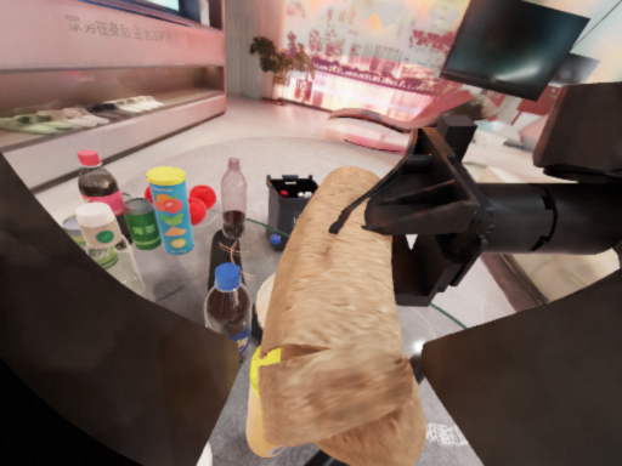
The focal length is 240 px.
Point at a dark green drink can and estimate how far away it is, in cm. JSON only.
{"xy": [141, 210], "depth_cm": 52.5}
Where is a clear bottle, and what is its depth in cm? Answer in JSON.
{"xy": [236, 203], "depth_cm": 60.1}
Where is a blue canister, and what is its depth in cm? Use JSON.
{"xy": [176, 229], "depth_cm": 55.2}
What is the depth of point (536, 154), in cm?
18.2
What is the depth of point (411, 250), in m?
0.222
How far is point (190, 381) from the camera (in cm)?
6.2
